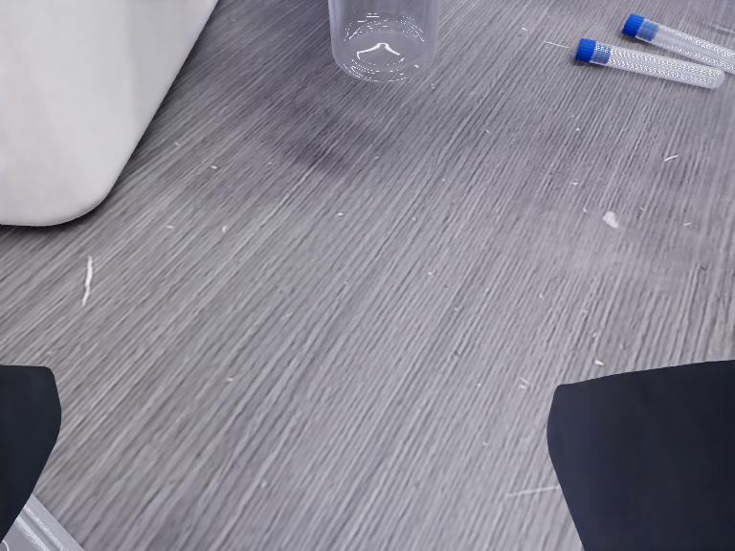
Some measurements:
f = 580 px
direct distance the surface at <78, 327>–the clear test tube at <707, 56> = 386mm
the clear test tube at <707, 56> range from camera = 363mm
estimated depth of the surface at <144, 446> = 206mm
